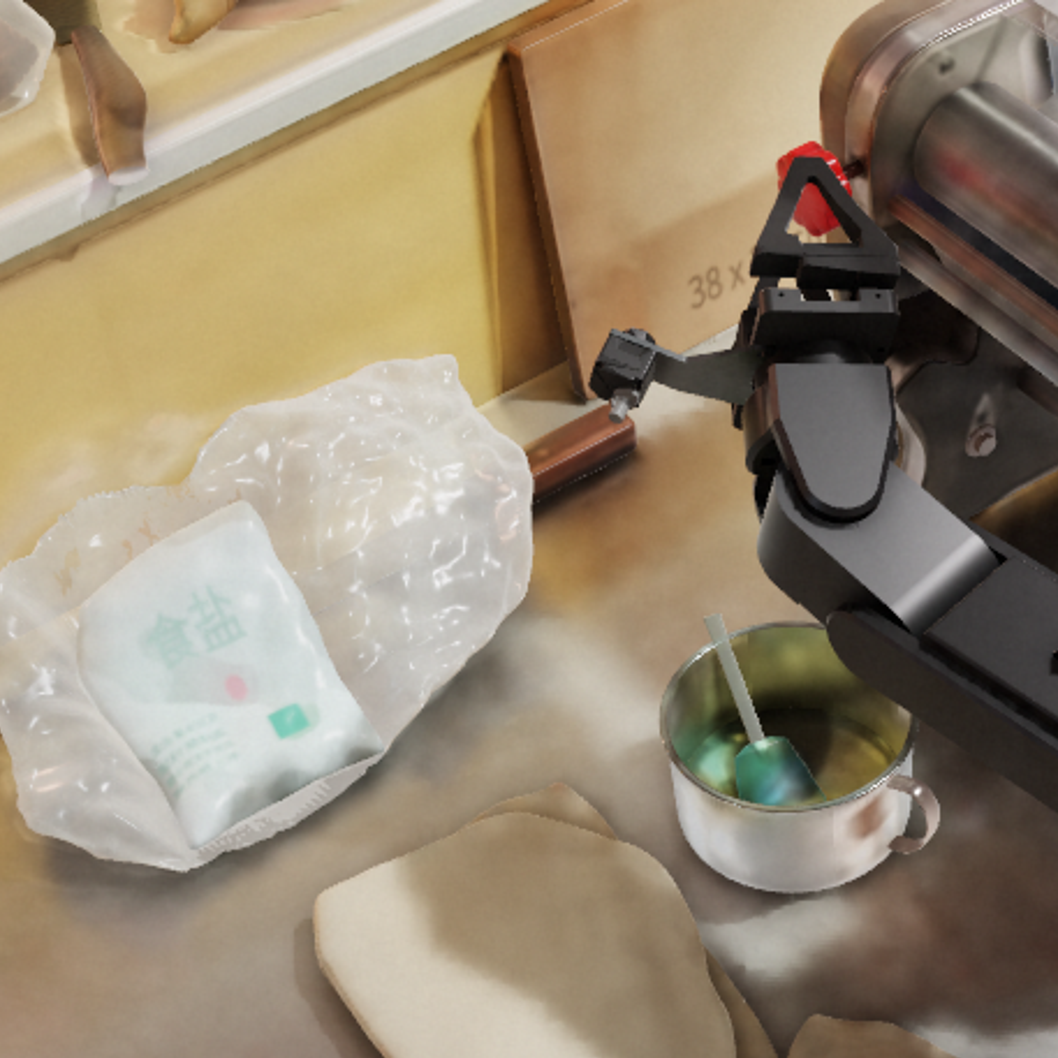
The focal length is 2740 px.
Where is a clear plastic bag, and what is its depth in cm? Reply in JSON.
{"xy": [424, 517], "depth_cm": 156.1}
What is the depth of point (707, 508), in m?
1.642
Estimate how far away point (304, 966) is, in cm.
143.3
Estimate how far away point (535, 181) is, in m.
1.633
